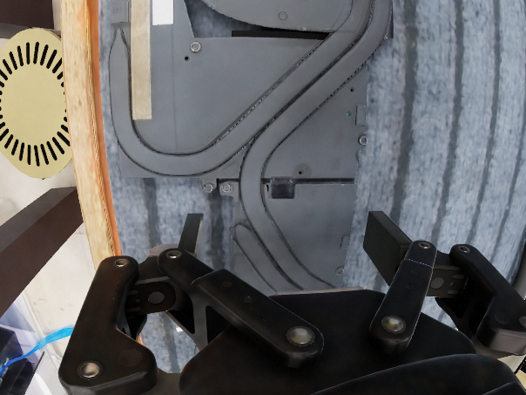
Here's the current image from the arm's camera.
Measured left/right from the fingertips, the spot at pixel 96,9 sits 10.6 centimeters to the left.
Seen from the wrist camera, the spot at pixel 96,9 sits off the gripper axis vertically, at 11.7 centimeters up.
The along-axis distance from the fingertips to the spot at pixel 96,9 works out to 2.2 centimeters.
